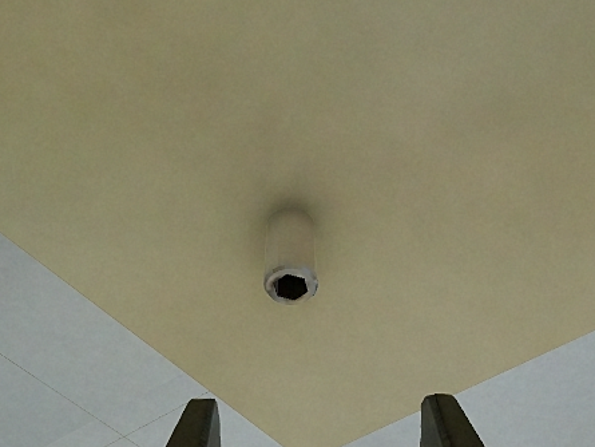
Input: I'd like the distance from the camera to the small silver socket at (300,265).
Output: 13.0 centimetres.
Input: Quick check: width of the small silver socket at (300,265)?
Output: 1.2 centimetres.
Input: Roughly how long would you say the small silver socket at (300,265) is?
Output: 2.4 centimetres.
